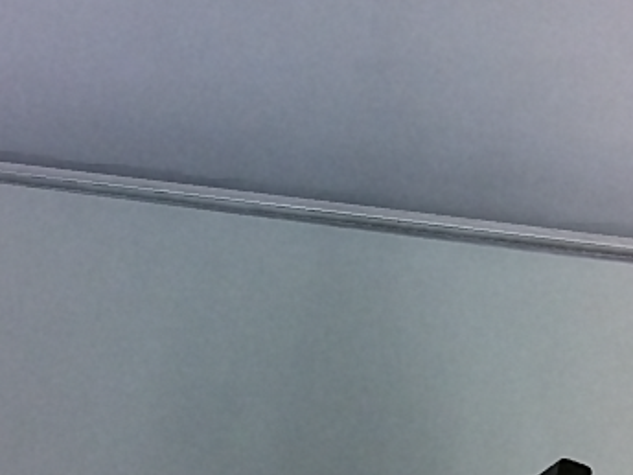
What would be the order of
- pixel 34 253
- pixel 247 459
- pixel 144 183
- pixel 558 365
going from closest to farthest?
pixel 247 459
pixel 558 365
pixel 34 253
pixel 144 183

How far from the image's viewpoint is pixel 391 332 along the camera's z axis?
36.0 cm

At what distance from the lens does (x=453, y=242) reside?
404 millimetres

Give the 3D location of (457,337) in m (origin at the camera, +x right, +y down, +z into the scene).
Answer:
(0.056, 0.040, 0.360)

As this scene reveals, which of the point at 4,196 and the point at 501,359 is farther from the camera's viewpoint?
the point at 4,196

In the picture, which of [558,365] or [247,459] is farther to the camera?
[558,365]

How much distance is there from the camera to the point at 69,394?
1.086 ft

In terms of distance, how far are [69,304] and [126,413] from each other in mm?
56

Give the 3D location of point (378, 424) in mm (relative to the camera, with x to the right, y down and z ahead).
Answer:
(22, 68, 330)

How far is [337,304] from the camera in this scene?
14.47 inches

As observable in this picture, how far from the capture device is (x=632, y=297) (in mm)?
381

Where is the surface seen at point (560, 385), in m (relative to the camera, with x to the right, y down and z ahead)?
(0.094, 0.057, 0.347)

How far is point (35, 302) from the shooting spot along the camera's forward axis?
0.359 m

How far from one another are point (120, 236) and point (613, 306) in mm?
207

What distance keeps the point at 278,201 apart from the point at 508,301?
0.367 ft

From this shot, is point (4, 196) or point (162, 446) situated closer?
point (162, 446)

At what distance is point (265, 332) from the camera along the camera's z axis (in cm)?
35.6

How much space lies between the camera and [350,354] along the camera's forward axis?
1.151 feet

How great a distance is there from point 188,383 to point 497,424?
0.375 feet

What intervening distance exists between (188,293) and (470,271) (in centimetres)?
11.7

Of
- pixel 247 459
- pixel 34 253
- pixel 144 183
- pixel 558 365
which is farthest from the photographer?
pixel 144 183

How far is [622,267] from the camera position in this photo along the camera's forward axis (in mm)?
392

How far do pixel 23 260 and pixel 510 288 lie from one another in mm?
198
